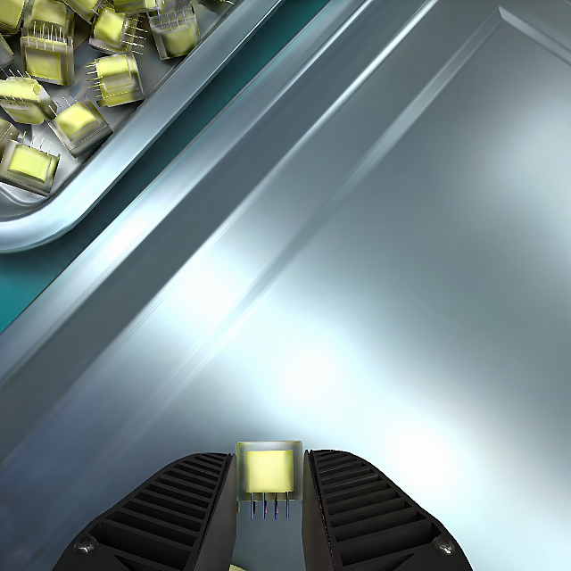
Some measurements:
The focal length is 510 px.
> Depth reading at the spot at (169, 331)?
18.1 centimeters
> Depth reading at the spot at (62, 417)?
17.3 centimeters
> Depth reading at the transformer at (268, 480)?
12.8 centimeters
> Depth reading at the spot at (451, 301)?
18.3 centimeters
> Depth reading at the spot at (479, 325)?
18.1 centimeters
